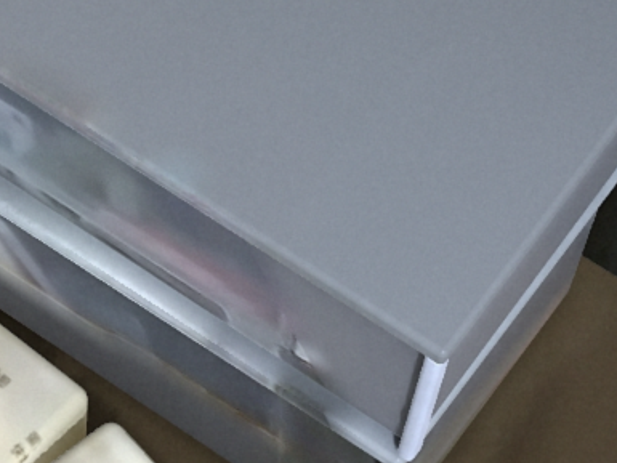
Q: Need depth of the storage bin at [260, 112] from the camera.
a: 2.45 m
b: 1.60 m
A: b
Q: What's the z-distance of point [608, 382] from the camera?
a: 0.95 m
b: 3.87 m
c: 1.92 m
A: c
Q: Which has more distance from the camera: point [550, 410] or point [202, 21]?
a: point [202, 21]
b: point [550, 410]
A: b
